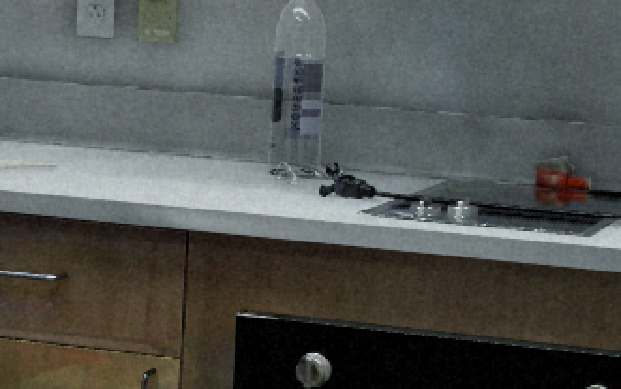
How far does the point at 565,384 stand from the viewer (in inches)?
113.11

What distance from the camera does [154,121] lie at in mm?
3681

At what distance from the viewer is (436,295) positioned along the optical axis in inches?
115.78

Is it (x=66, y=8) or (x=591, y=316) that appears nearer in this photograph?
(x=591, y=316)

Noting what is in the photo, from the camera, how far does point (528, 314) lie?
2.905m

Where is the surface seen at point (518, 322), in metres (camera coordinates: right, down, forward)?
(0.266, 0.163, 2.910)

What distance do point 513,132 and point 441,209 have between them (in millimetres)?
441

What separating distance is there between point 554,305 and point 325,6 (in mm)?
871

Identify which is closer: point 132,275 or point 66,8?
point 132,275

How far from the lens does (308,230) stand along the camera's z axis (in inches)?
116.67

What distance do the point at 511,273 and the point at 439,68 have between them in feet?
2.310

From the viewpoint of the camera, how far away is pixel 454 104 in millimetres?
3542

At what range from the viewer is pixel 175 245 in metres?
3.046

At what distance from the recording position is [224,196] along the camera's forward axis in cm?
315.2

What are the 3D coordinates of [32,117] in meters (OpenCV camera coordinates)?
(-0.458, -0.127, 3.748)

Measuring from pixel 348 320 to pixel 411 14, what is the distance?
730mm

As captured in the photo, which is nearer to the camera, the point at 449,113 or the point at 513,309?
the point at 513,309
